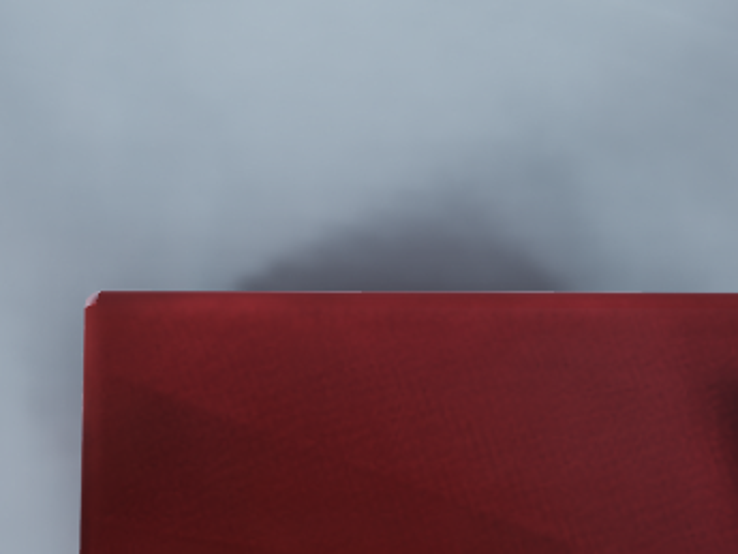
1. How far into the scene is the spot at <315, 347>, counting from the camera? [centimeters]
That's 7 cm.
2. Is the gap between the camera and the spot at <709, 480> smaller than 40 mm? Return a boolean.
false
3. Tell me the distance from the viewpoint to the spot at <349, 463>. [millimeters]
Close to 71 mm.
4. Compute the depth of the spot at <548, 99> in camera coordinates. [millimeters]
About 122 mm.
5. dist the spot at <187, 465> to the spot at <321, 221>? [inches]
Estimated: 2 in.
